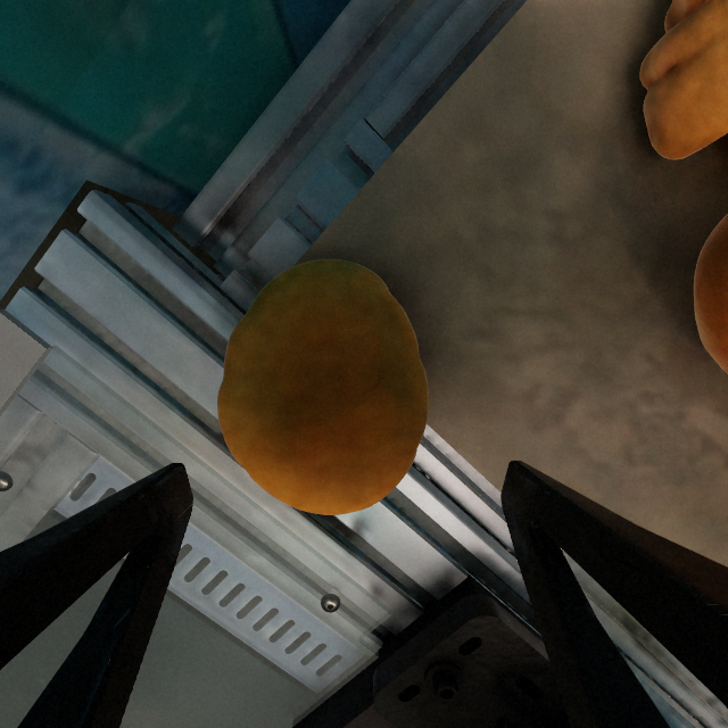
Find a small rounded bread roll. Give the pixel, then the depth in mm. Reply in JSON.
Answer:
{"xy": [282, 400], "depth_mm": 99}

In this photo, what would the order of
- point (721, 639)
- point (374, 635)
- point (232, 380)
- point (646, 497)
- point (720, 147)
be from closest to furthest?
1. point (721, 639)
2. point (232, 380)
3. point (720, 147)
4. point (646, 497)
5. point (374, 635)

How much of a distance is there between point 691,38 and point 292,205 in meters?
0.141

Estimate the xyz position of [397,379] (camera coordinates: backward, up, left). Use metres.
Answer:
(-0.102, -0.005, -0.010)

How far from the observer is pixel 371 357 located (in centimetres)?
10.1

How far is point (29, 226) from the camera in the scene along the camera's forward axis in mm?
119

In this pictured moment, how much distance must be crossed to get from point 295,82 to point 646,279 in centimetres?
16.8

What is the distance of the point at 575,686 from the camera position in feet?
0.212

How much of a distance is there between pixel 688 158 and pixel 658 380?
0.277 ft

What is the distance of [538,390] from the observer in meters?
0.143

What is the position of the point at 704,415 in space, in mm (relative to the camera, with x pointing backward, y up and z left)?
(-146, -22, -147)

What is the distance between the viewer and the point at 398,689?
143 mm

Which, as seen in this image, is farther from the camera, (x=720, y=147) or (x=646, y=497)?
(x=646, y=497)

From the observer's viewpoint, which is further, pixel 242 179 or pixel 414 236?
pixel 242 179

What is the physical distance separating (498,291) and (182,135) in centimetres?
14.9

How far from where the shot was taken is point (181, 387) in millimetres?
143

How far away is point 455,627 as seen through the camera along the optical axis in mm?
138

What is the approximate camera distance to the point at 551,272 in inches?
5.20
